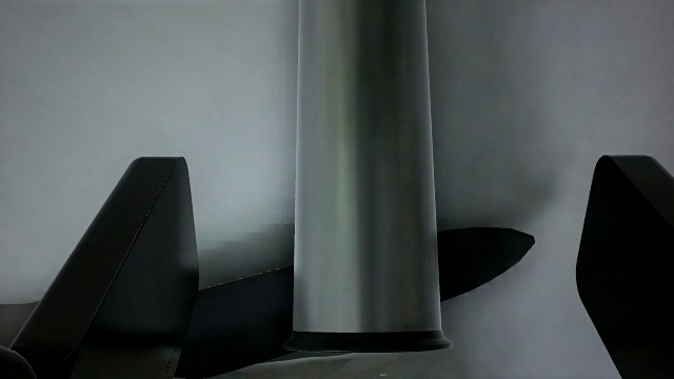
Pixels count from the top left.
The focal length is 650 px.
| alignment offset from the tool axis to the spot at x=195, y=21 (millimeters; count left and up as positive) | 39, 10 |
| claw tip to the spot at x=105, y=103 distance (millimeters) | 78 |
| the spot at x=252, y=163 distance along gripper axis (millimeters) | 50 |
| required lateral move for the spot at x=252, y=163 | left |
